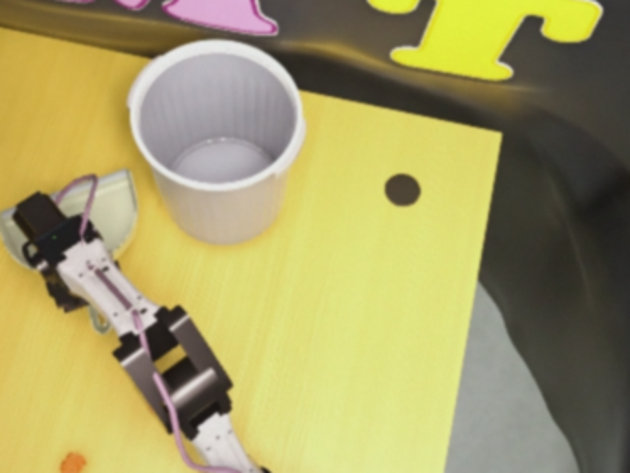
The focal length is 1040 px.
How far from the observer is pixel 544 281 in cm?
204.8

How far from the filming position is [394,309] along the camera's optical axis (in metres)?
1.638

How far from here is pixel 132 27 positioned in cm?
162.1

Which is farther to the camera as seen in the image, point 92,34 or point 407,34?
point 92,34

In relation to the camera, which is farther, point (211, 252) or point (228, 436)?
point (211, 252)

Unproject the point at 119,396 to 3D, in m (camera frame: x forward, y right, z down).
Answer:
(1.568, -0.292, 0.239)

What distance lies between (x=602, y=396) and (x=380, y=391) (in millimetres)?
574

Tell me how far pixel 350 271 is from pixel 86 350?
1.391 feet

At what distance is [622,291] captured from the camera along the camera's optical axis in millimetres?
1751

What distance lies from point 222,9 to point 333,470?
2.226 ft

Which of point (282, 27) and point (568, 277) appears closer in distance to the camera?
point (282, 27)

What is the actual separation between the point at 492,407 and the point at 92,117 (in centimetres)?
113.2

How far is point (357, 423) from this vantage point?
156.4 centimetres

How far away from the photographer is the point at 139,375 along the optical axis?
1141 mm

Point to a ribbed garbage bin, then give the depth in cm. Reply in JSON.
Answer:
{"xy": [201, 152], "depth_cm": 172.8}

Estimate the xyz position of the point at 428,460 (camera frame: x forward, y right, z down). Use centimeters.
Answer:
(154.6, 16.9, 33.4)

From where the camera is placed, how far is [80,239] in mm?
1277

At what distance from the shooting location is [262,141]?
1.710m
